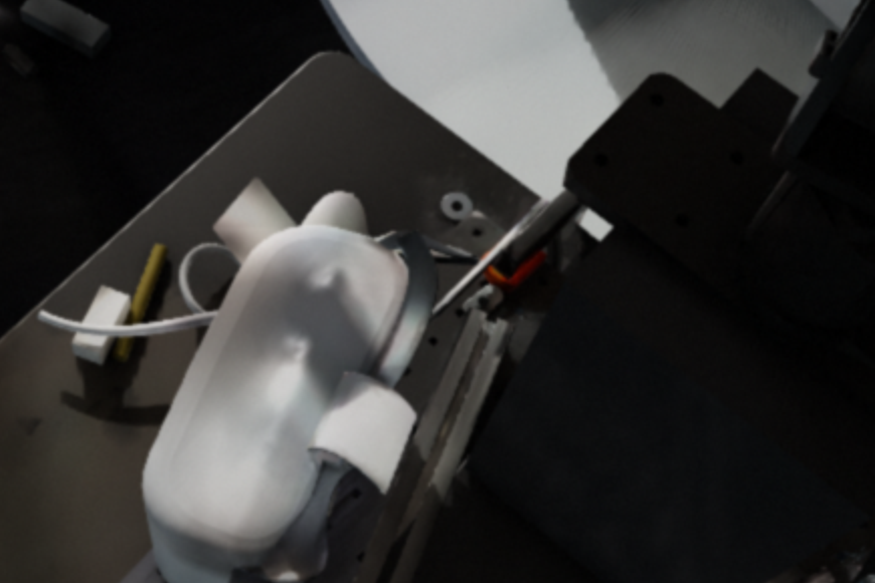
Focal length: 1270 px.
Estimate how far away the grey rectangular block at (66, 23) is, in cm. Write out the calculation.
Physical span: about 13.6 cm
Endpoints: (26, 2), (105, 44)
Apparent span = sqrt((105 - 26)^2 + (44 - 2)^2) = 89 px
Distance from the camera = focal length * physical span / apparent span = 1270 * 13.6 / 89 = 194.1 cm
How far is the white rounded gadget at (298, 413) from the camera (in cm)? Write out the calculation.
Physical span: about 10.9 cm
Endpoints: (191, 364), (399, 460)
Apparent span = sqrt((399 - 191)^2 + (460 - 364)^2) = 229 px
Distance from the camera = focal length * physical span / apparent span = 1270 * 10.9 / 229 = 60.4 cm
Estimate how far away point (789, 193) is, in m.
0.45
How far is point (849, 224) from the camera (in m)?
0.43
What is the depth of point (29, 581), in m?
0.68
